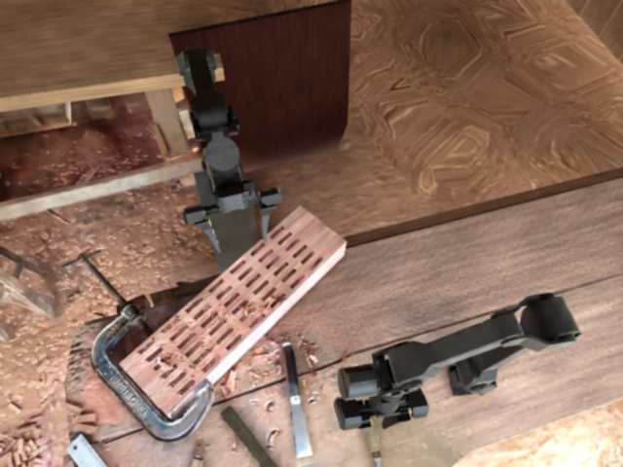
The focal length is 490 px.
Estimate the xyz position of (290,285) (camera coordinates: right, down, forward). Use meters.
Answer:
(-0.049, 0.121, 1.134)

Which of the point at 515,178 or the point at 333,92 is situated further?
the point at 515,178

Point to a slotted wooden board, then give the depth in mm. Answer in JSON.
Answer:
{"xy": [161, 359], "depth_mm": 1025}

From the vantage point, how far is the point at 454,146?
2374 millimetres

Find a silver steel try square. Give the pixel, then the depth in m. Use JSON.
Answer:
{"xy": [88, 458], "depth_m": 0.997}

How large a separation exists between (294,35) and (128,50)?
582mm

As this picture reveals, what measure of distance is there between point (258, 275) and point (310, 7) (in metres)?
1.055

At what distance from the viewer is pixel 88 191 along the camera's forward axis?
1.971 meters

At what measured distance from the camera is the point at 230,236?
1466mm

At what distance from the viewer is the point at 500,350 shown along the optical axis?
2.917 feet

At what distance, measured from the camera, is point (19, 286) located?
5.567ft

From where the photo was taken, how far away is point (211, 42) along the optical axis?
1.662 m

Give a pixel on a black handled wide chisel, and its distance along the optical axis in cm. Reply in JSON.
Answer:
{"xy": [290, 372], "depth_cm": 108.8}

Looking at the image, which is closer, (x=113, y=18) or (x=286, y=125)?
(x=113, y=18)

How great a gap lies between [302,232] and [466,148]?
4.778 ft

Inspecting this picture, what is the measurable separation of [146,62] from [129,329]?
0.983 m

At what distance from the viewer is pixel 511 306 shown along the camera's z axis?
1.234 meters

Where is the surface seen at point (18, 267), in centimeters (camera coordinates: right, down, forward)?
(-106.6, 12.2, 177.4)

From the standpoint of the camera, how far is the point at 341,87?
2.006 metres

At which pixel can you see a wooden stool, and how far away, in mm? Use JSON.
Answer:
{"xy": [12, 279], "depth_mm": 1669}

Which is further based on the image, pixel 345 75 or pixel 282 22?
pixel 345 75
